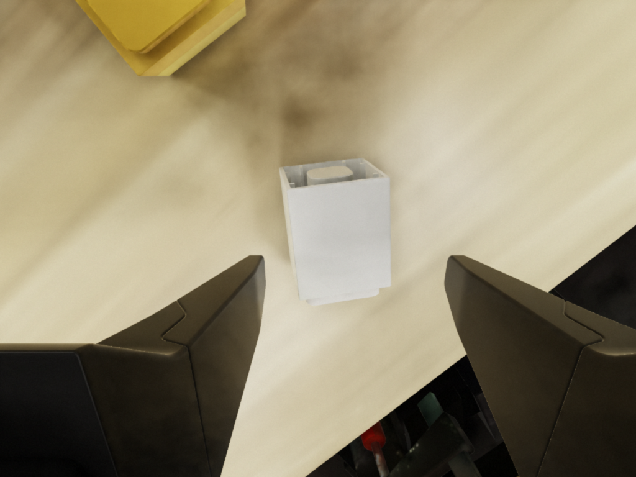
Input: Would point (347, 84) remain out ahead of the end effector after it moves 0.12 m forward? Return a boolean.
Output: False
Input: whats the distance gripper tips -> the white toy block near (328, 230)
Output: 0.017 m.
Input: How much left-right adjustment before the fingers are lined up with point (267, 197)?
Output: Left 0.030 m.
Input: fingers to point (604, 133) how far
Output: 0.128 m.
